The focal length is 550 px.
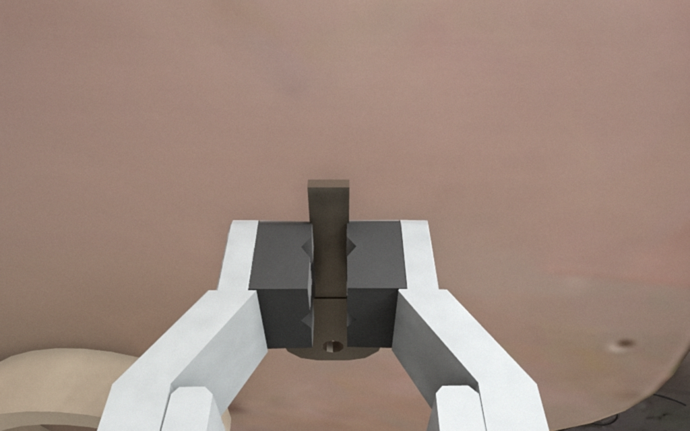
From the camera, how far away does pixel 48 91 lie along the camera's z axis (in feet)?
0.366

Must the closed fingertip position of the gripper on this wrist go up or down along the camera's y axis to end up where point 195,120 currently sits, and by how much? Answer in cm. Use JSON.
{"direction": "up", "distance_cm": 2.5}

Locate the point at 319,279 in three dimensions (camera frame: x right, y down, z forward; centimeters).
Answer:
(-0.5, 1.3, 10.8)

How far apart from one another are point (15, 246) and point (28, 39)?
0.065m

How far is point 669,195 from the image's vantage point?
5.04 inches

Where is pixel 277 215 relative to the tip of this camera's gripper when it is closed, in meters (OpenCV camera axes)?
(-0.014, -0.004, 0.030)

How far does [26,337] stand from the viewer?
177 mm

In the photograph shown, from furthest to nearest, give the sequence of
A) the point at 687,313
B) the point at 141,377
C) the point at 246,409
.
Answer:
the point at 246,409
the point at 687,313
the point at 141,377

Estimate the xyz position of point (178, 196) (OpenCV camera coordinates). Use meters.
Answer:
(-0.040, -0.005, 0.131)

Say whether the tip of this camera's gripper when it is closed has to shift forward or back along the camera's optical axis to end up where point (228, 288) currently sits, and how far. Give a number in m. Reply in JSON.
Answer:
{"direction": "back", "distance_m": 0.020}

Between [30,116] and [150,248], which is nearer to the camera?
[30,116]

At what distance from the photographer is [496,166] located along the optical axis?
0.123 m

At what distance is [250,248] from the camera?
0.301 ft

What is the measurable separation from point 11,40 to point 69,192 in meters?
0.039

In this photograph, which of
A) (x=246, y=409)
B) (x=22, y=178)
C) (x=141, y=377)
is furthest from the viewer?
(x=246, y=409)

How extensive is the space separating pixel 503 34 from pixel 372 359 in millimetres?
117

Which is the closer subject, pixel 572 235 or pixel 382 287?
pixel 382 287

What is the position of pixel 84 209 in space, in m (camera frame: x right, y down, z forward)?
(-0.065, -0.001, 0.135)

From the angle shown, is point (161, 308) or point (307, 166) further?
point (161, 308)

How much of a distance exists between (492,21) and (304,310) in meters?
0.062

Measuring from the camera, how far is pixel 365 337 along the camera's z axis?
0.316 ft

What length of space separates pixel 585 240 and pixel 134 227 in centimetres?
11.5

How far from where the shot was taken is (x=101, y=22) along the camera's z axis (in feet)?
0.330

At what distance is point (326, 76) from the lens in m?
0.108

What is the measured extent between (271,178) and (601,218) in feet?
0.265

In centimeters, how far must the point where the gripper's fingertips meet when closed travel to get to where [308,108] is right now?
2.8

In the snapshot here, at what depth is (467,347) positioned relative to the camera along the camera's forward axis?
77mm
